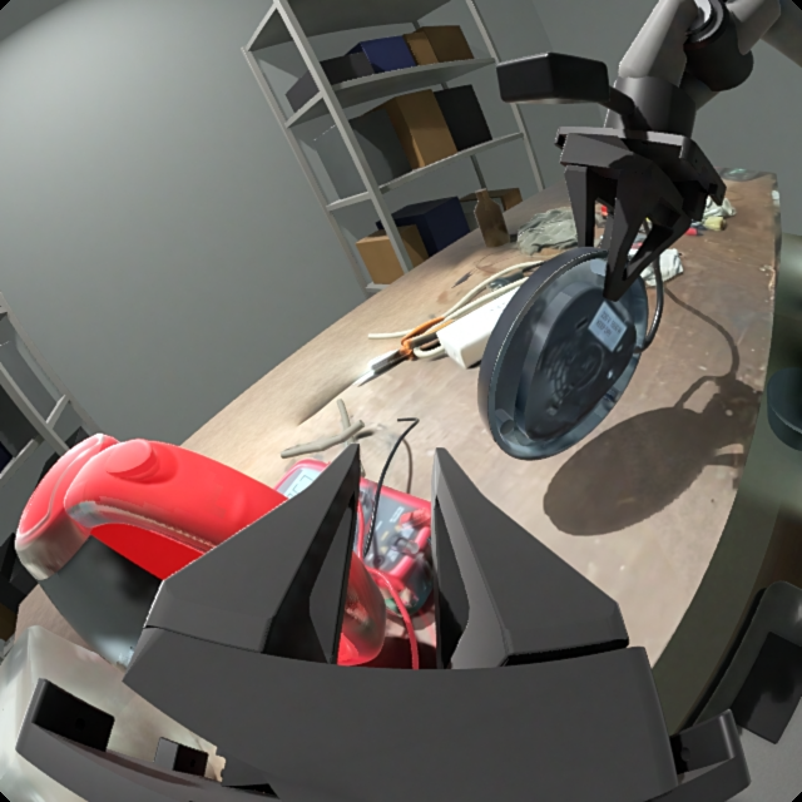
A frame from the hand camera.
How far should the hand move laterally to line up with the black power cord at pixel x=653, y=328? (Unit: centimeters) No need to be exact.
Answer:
20 centimeters to the right
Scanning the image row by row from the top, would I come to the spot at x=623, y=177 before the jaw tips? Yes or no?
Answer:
Yes
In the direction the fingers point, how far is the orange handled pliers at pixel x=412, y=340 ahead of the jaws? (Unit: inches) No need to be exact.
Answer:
15 inches
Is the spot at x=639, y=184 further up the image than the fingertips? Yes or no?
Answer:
Yes
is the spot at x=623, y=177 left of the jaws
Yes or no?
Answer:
No
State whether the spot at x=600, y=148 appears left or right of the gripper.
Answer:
Right
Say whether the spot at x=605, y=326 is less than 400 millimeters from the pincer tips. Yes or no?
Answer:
Yes
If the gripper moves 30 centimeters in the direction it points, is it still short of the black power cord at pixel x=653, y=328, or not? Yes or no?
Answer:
No
